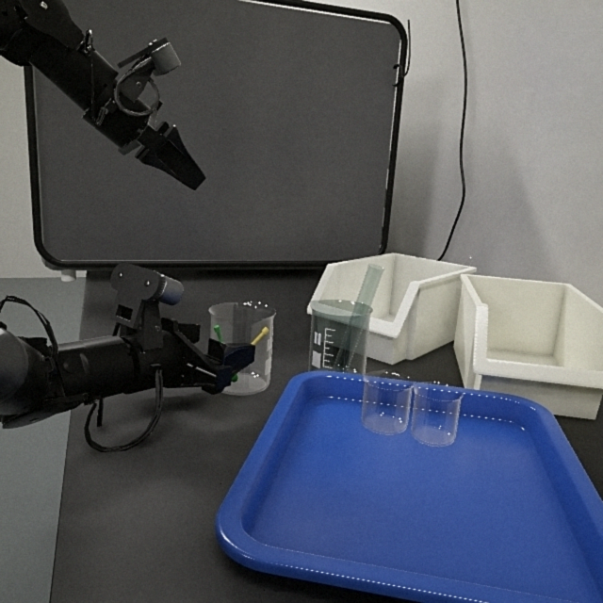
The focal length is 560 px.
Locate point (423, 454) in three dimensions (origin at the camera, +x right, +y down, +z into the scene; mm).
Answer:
(118, 148, 542)

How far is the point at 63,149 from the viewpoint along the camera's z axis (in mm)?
1049

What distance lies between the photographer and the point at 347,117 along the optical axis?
1.211 m

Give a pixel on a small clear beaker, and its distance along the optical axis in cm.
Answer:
[430, 407], 54.6 cm

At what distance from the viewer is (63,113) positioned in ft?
3.391

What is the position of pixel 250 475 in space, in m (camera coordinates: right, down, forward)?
(-0.041, 0.137, 0.444)

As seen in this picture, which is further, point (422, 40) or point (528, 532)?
point (422, 40)

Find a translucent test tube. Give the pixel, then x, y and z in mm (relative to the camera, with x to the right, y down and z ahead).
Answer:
(363, 306), at (75, 6, 686)

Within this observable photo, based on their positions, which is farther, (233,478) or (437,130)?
(437,130)

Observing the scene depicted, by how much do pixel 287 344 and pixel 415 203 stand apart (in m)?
0.774

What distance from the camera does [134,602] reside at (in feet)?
1.143

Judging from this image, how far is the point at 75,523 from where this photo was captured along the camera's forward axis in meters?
0.417

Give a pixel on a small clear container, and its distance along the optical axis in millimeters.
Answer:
[382, 384], 609 millimeters

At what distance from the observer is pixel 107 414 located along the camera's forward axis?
0.589 meters

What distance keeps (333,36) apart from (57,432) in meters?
1.646

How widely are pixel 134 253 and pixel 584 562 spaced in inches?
37.69

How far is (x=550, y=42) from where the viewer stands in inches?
39.96

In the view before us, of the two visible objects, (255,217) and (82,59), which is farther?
(255,217)

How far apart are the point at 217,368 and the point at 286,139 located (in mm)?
760

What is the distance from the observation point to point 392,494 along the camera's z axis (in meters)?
0.474
